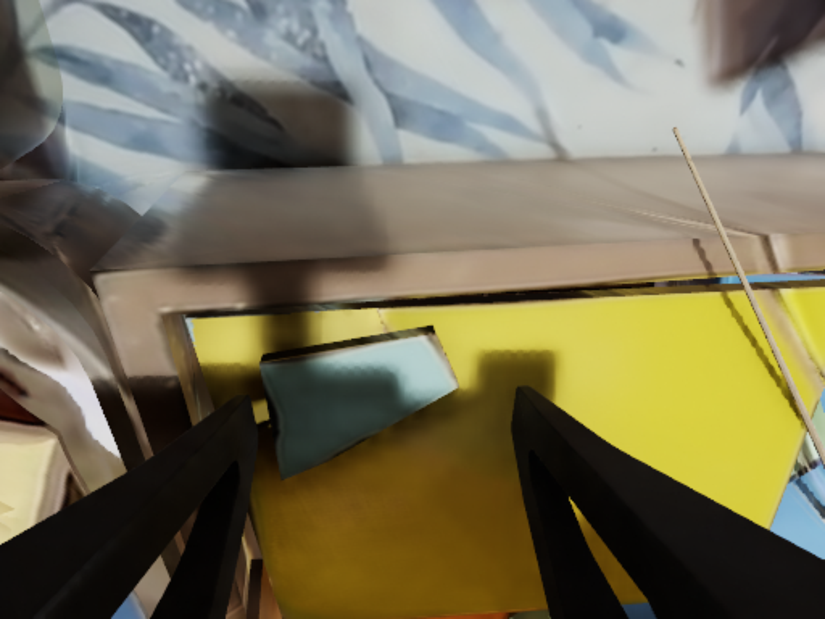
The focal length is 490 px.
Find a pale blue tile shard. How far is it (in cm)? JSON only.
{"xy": [397, 379], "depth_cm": 12.0}
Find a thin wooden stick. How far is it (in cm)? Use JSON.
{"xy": [764, 329], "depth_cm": 11.4}
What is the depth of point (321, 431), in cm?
12.5
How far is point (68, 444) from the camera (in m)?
0.149
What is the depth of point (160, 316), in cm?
10.3
